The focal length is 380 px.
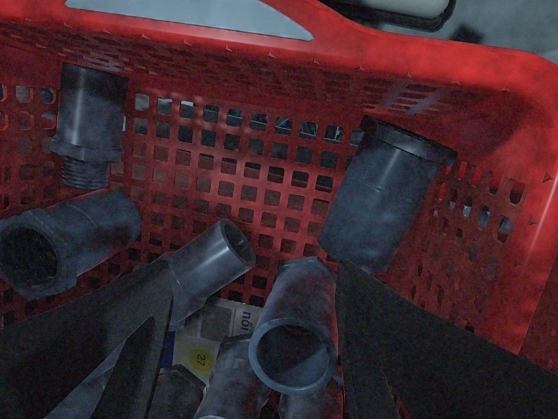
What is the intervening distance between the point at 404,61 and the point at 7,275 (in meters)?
0.17

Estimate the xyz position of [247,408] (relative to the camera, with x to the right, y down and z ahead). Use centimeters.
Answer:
(-1.4, 8.7, 16.5)

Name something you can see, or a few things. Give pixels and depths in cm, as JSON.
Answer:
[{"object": "grey hex-ended fitting", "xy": [48, 268], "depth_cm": 16.8}]

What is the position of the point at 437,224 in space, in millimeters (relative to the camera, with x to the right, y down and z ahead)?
(64, 6, 153)

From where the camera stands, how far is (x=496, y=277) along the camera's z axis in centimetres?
10.8

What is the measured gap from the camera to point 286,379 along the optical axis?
0.486 feet

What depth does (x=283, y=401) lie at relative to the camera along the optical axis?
7.43 inches

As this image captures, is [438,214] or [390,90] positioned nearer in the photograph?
[390,90]

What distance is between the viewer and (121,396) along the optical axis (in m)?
0.08

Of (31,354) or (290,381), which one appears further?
(290,381)

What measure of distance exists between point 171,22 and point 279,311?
10.2cm

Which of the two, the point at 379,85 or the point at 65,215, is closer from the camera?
the point at 379,85

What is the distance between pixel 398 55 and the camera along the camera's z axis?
9.2cm

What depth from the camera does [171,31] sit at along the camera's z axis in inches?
3.91

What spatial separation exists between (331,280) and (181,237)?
3.20 inches

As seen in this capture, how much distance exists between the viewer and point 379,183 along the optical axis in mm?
141

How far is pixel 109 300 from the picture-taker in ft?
0.22

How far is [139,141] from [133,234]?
1.90 inches
